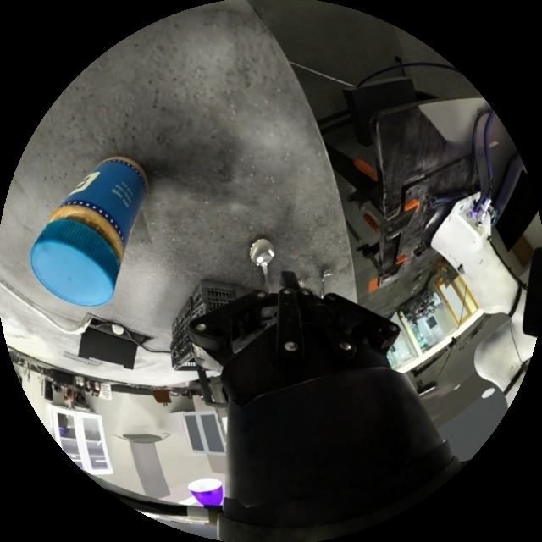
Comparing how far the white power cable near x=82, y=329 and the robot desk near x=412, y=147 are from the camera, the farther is the white power cable.
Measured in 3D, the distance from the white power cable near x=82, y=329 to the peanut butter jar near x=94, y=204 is 48.0 cm.
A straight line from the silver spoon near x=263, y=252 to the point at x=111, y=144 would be 26.2 cm long.
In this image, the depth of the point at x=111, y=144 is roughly 11.0 cm.
